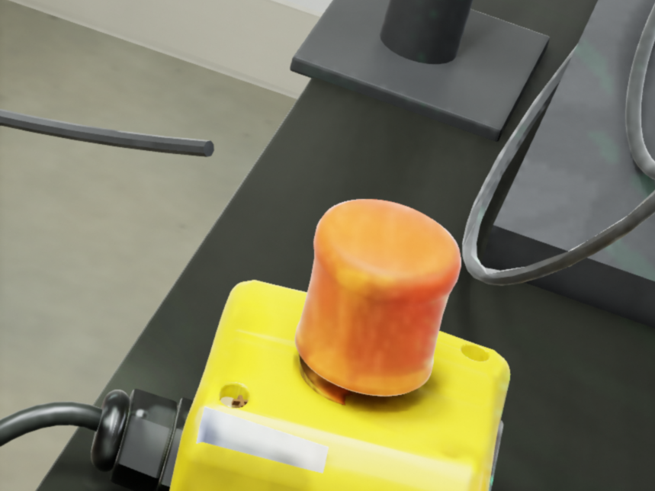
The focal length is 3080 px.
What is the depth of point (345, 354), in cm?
76.3
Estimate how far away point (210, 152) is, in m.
0.940
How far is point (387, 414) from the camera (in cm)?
77.3
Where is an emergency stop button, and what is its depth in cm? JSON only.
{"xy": [367, 334], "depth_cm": 75.9}
